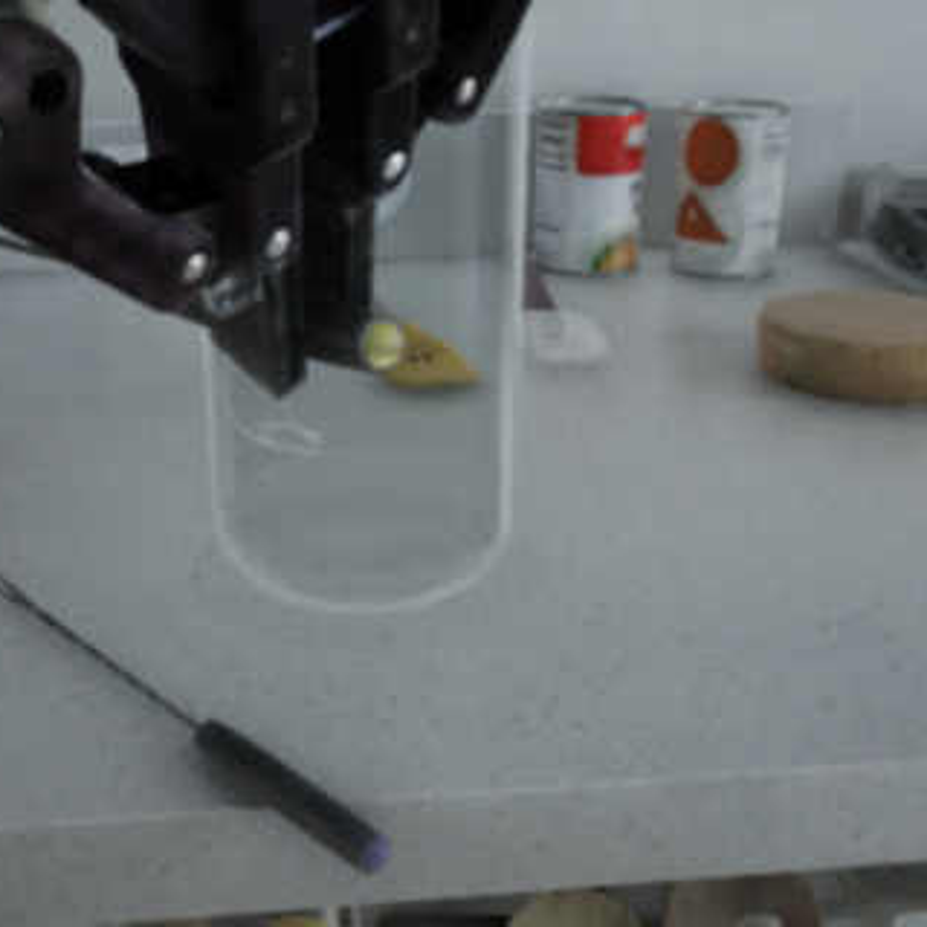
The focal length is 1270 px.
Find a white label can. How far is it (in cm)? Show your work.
Position in the image: (731, 233)
Edge pixels: (721, 280), (735, 102)
Apparent size = √((735 − 721)² + (280 − 102)²) = 179 px
Real size ≈ 12.5 cm
Distance = focal length × real size / apparent size = 1270 × 12.5 / 179 = 88.7 cm
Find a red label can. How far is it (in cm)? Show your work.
Position in the image: (572, 201)
Edge pixels: (585, 275), (594, 98)
Apparent size = √((594 − 585)² + (275 − 98)²) = 177 px
Real size ≈ 12.6 cm
Distance = focal length × real size / apparent size = 1270 × 12.6 / 177 = 90.4 cm
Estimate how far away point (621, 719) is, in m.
0.395
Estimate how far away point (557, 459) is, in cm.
58.7
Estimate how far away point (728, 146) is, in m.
0.837
